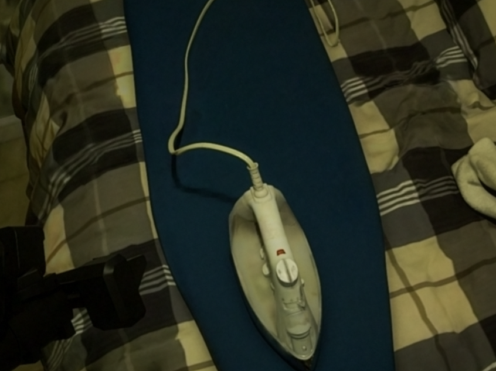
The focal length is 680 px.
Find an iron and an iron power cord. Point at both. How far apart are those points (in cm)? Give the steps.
Iron: at (282, 280), depth: about 83.5 cm
Iron power cord: at (257, 182), depth: about 89.7 cm
Gap in the image plane: about 12.4 cm
Depth gap = 89.7 - 83.5 = 6.2 cm
Total distance = sqrt(gap in the image plane^2 + depth gap^2) = sqrt(12.4^2 + 6.2^2) = 13.9 cm
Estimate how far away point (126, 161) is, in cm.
114.1
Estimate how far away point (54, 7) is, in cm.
140.6
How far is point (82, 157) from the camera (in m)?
1.188
